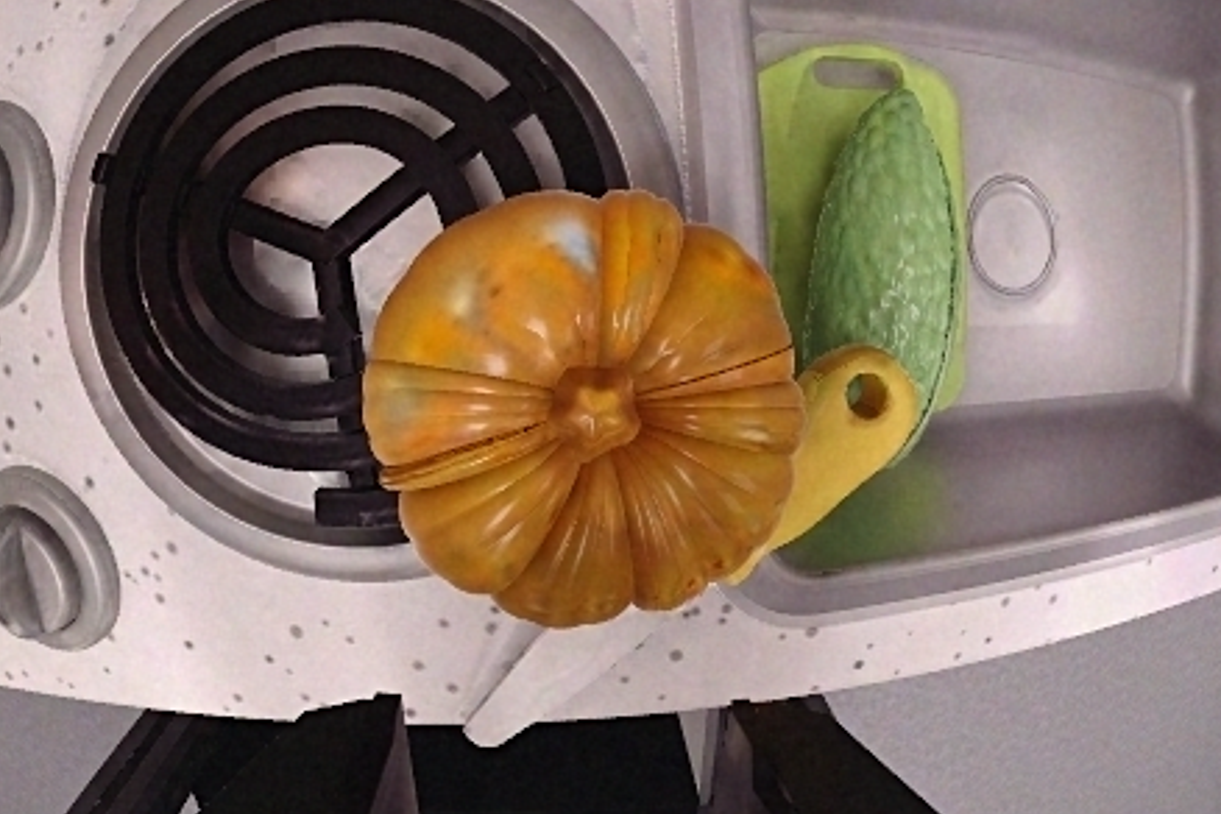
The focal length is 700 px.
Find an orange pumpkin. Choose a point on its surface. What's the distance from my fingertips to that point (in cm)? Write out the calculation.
Where the fingertips would meet: pixel (567, 764), depth ≈ 8.3 cm
Orange pumpkin: pixel (475, 514), depth ≈ 7.9 cm
Forward = object depth - fingertip depth = 7.9 - 8.3 = -0.4 cm
Right of the fingertips ≈ -1.1 cm
Down from the fingertips ≈ -3.4 cm
Distance = sqrt(forward^2 + right^2 + down^2) = sqrt((-0.4)^2 + (-1.1)^2 + (-3.4)^2) = 3.6 cm
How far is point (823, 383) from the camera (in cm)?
12.6
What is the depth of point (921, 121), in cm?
15.1
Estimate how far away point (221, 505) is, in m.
0.136
